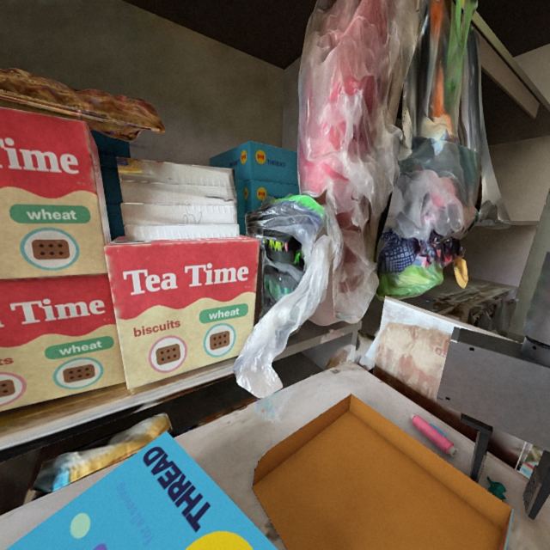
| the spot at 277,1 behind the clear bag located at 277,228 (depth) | 0.100 metres. |
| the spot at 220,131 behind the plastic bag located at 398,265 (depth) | 0.091 metres. |
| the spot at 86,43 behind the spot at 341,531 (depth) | 0.210 metres. |
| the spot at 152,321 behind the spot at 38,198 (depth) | 0.070 metres. |
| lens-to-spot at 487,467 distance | 0.302 metres. |
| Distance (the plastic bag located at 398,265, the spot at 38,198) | 0.585 metres. |
